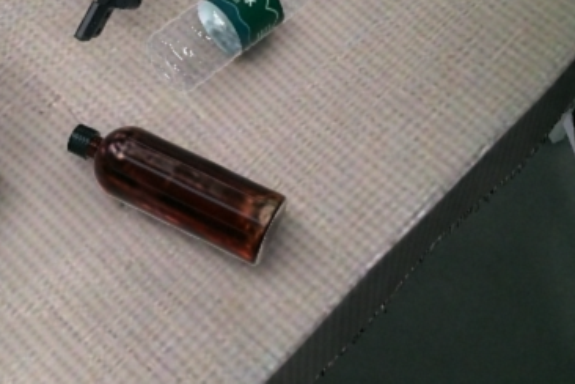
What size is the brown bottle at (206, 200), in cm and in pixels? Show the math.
Physical span ≈ 17.8 cm
Edges: (89, 143), (276, 234)
Span in the image = √((276 - 89)² + (234 - 143)²) = 208 px
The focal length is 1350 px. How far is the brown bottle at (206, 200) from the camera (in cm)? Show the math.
Distance = focal length × physical span / span in the image = 1350 × 17.8 / 208 = 115.5 cm
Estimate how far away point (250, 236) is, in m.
1.11
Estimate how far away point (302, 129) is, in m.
1.22
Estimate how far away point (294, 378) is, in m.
1.17
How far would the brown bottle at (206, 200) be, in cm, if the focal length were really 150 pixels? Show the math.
Distance = focal length × physical span / span in the image = 150 × 17.8 / 208 = 12.8 cm
